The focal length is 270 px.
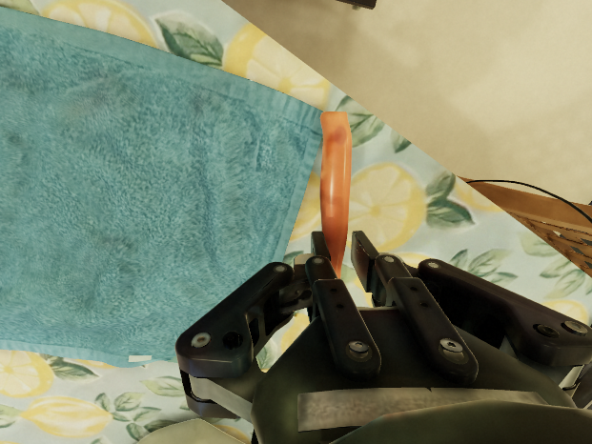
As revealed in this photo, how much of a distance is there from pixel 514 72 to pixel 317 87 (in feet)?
3.456

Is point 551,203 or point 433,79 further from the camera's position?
point 433,79

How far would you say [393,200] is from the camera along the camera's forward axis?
0.219m

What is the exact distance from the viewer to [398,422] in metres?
0.039

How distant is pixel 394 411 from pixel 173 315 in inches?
9.18

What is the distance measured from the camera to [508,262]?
244 millimetres

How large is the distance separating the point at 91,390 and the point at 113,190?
23.3 centimetres

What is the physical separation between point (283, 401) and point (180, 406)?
30.9 centimetres

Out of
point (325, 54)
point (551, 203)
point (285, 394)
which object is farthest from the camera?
point (325, 54)

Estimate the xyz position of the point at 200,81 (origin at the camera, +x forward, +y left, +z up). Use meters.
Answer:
(0.180, 0.064, 0.095)

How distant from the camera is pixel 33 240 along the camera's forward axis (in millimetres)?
216

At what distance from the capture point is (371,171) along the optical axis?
20.9cm

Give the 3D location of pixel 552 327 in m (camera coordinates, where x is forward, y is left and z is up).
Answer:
(0.085, -0.082, -0.034)

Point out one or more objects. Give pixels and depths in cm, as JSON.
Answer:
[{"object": "orange handled utensil", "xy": [335, 181], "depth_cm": 15.1}]

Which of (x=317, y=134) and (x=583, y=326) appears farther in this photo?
(x=317, y=134)

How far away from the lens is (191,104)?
0.608 ft

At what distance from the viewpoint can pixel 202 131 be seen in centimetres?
18.7

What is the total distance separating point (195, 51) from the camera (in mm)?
176
